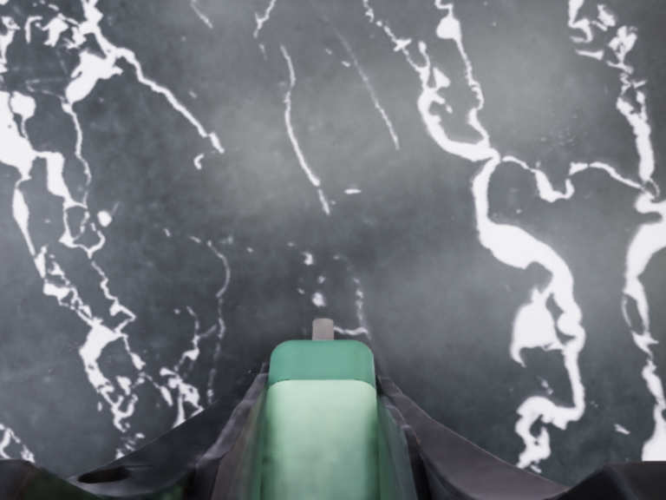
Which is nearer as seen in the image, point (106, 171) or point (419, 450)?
point (419, 450)

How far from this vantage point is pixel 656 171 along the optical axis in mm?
155

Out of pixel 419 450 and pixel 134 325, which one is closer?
pixel 419 450

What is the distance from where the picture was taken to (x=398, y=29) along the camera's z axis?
15.3cm

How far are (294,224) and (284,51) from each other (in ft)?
0.177

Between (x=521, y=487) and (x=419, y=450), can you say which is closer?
(x=521, y=487)

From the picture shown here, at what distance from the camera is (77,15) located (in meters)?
0.154

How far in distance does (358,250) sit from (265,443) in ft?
0.222

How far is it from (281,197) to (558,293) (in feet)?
0.307

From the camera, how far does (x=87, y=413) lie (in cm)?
16.2

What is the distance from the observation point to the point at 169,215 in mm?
158

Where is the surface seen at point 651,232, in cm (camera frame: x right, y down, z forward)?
(10.1, -0.6, 15.6)

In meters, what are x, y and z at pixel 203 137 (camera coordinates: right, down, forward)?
(-0.041, -0.036, 0.156)

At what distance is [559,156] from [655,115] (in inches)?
1.25

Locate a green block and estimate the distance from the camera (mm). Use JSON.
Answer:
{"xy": [339, 437], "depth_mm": 109}

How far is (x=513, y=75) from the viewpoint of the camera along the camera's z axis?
0.503 ft

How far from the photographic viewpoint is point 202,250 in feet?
0.519

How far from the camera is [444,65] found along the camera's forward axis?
0.153m
